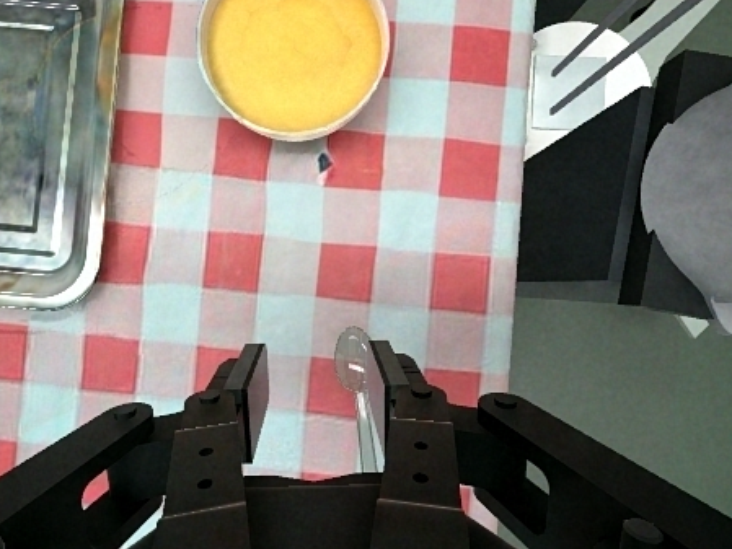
> Q: distance between the spot at pixel x=302, y=535 and the grey spoon at x=346, y=365, in inches? Roughly is fine. Tell me briefly.
10 inches or so.
> what is distance between the spot at pixel x=88, y=56 and the bowl at x=204, y=23
I need it in inches. Roughly is fine. Answer in a sentence.
My estimate is 4 inches.
> the grey spoon at x=346, y=365 or the bowl at x=204, y=23 nearer to camera
Answer in a sentence.
The bowl is closer to the camera.
> How far does the camera sit from the spot at pixel x=302, y=535, in inches? Roughly is fine. Answer in a sentence.
Its depth is about 3 inches.
> please estimate depth for the spot at pixel x=258, y=512
I need it in inches. Roughly is fine. Tell me briefly.
About 3 inches from the camera.
> I need the actual distance from the spot at pixel x=553, y=502 to the spot at pixel x=258, y=512, not the on-screen one. I need it in inches. Roughly is fine. Answer in a sentence.
It comes to 2 inches.
